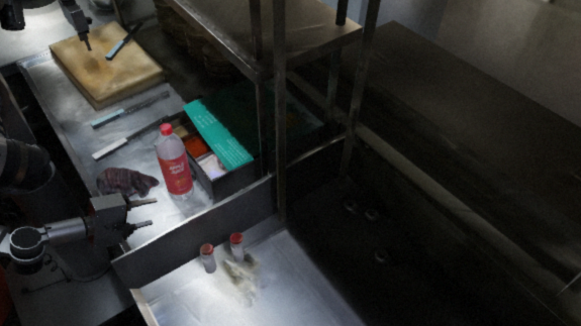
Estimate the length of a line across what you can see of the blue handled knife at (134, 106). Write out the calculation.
Real size ≈ 31.3 cm
Opposite edges: (91, 126), (168, 91)
Size in pixels = √((168 − 91)² + (126 − 91)²) = 85 px
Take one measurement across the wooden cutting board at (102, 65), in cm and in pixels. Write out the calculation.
Real size ≈ 30.1 cm
Opposite edges: (71, 79), (141, 48)
Size in pixels = √((141 − 71)² + (79 − 48)²) = 77 px
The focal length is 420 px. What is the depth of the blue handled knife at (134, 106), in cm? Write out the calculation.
Depth = focal length × real size / size in pixels = 420 × 31.3 / 85 = 154.7 cm
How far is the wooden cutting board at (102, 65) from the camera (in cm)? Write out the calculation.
Depth = focal length × real size / size in pixels = 420 × 30.1 / 77 = 164.2 cm
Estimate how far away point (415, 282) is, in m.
1.159
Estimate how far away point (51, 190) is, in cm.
131.9
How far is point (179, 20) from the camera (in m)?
1.734
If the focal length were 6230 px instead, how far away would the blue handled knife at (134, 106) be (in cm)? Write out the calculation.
Depth = focal length × real size / size in pixels = 6230 × 31.3 / 85 = 2294.1 cm
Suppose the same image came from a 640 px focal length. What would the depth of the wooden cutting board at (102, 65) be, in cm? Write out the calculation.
Depth = focal length × real size / size in pixels = 640 × 30.1 / 77 = 250.2 cm
